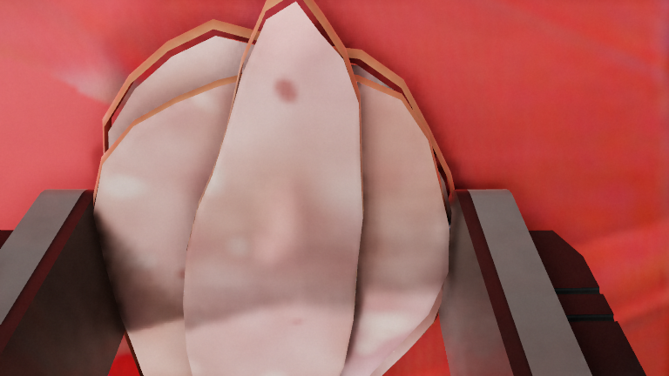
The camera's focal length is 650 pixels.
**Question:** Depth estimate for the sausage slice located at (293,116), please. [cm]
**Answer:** 6.6

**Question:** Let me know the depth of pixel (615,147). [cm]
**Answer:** 8.7

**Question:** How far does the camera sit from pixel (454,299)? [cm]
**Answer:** 8.0

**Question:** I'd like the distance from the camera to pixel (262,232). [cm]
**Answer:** 7.5

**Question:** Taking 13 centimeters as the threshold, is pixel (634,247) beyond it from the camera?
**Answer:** nope

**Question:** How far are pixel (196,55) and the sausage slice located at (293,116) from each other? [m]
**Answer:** 0.013

